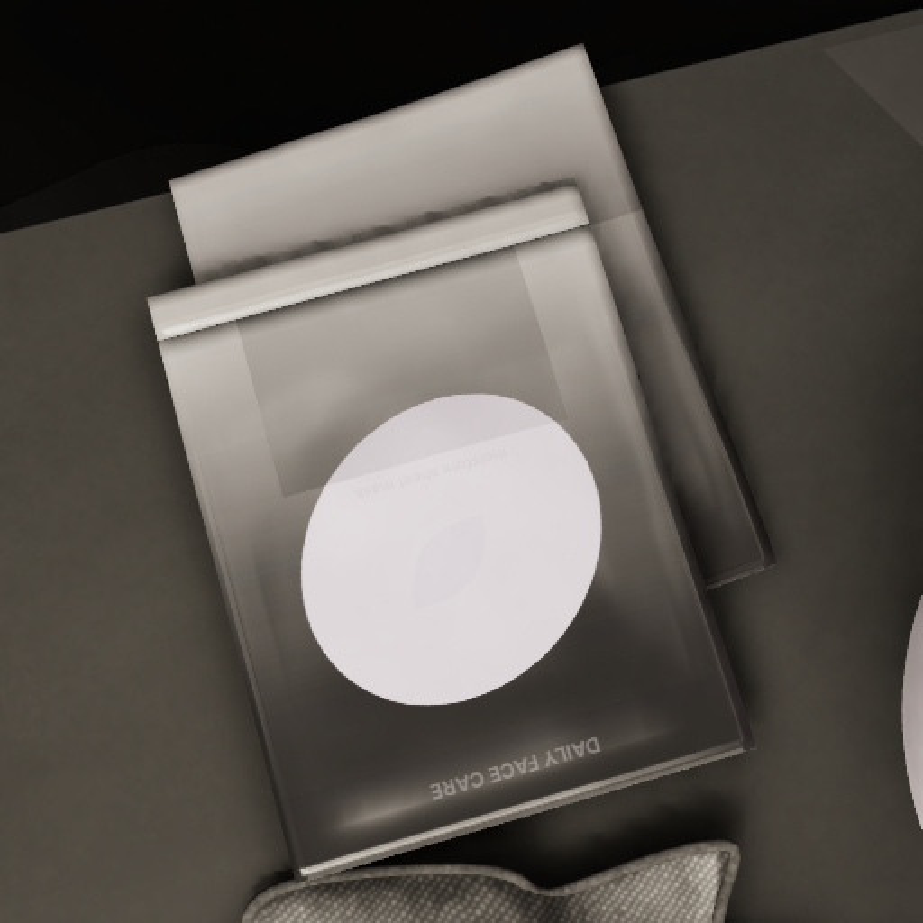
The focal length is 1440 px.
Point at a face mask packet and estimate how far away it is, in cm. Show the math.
Pixel: (366, 442)
Edges: (369, 283), (526, 816)
Size in pixels = sqrt((526 - 369)**2 + (816 - 283)**2) = 556 px
Actual size ~ 15.3 cm
Distance from the camera = focal length * actual size / size in pixels = 1440 * 15.3 / 556 = 39.6 cm
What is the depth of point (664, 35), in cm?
115.5
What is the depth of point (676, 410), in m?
0.408
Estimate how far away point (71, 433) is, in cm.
41.3
